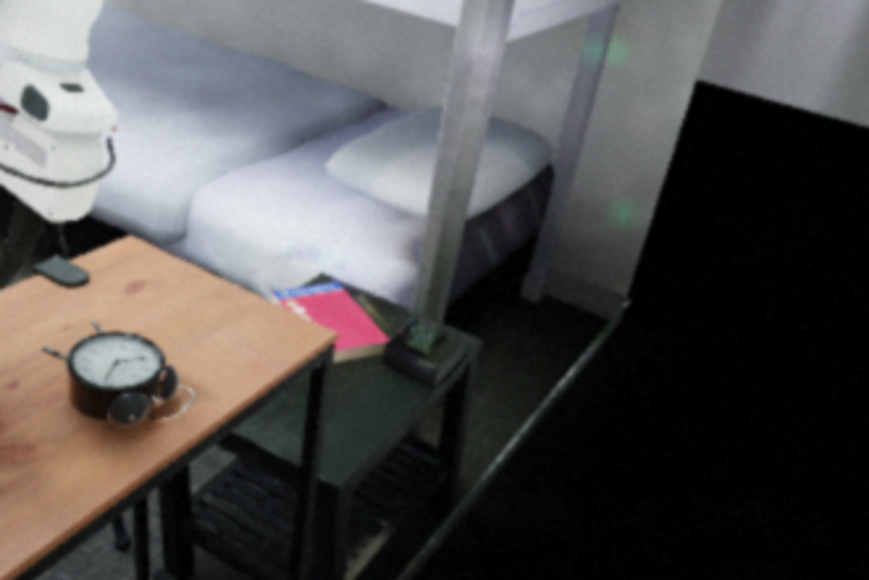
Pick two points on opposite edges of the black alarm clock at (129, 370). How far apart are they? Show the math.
Real size: about 10.0 cm
Edges: (71, 403), (162, 353)
Size in the image = sqrt((162 - 71)^2 + (403 - 353)^2) = 104 px
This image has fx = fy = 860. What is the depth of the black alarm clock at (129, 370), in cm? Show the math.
Distance = focal length * real size / size in the image = 860 * 10.0 / 104 = 82.7 cm
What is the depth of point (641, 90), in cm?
240.2
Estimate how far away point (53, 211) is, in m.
0.72
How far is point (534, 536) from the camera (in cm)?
184.0
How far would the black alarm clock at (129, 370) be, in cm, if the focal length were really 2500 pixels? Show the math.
Distance = focal length * real size / size in the image = 2500 * 10.0 / 104 = 240.4 cm
